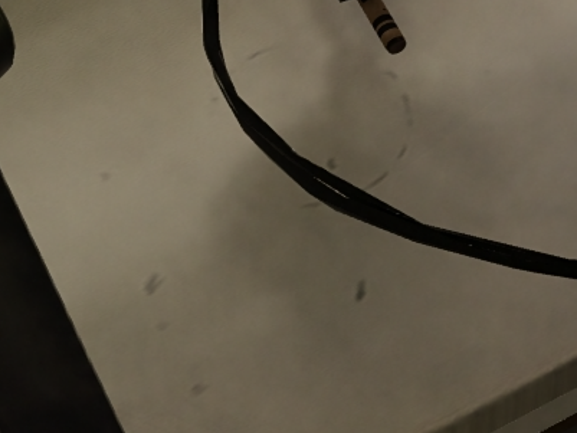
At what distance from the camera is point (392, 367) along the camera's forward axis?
28.47 inches

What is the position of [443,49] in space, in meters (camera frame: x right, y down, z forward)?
(0.058, -0.063, 0.795)

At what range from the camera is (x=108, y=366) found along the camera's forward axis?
0.728 metres

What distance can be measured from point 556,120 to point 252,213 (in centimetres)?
11.7

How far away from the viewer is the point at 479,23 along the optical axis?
801mm

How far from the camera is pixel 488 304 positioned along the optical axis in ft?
2.411

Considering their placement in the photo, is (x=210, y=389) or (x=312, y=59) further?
(x=312, y=59)

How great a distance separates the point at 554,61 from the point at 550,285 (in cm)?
9.8

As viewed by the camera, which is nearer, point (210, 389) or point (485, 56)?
point (210, 389)

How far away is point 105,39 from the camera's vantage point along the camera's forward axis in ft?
2.639

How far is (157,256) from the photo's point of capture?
0.751 m

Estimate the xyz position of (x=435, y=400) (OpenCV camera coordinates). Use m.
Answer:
(0.049, 0.062, 0.715)

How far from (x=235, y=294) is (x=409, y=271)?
6.1 centimetres

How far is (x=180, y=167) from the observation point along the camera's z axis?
771 mm

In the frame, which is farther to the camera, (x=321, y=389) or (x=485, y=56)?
(x=485, y=56)

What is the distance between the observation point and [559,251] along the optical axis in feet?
2.445

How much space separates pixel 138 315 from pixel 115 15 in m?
0.133
